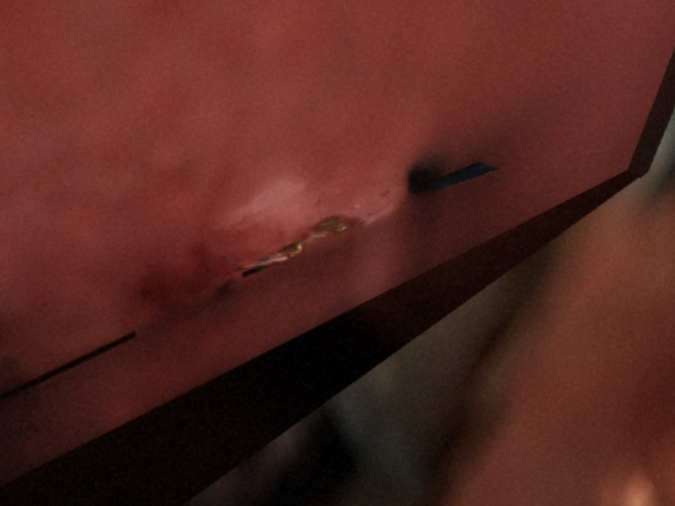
Measure the point at column 474, row 172 to the point at column 427, row 190, straight line. Use meters. Return JSON. Answer: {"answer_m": 0.22}
What's the distance to the point at column 427, row 190 from the camera position in meters? Return JSON. Answer: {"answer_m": 2.69}
What distance separates the point at column 472, row 169 from the point at column 245, row 272 in meters? Return JSON. Answer: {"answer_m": 1.01}
Who's closer to the camera, the point at column 245, row 272 or the point at column 423, row 186? Return JSON. Answer: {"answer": "point at column 245, row 272"}
Range to the point at column 472, row 169 in meters? Return JSON. Answer: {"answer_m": 2.79}
The point at column 474, row 172 — depth in meters? Return JSON. Answer: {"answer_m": 2.78}
How far from the point at column 288, row 251 is the point at column 278, row 262 in meters? Return JSON. Answer: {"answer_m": 0.05}
Estimate depth: the point at column 278, row 262. Use meters. Return JSON. Answer: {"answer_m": 2.39}
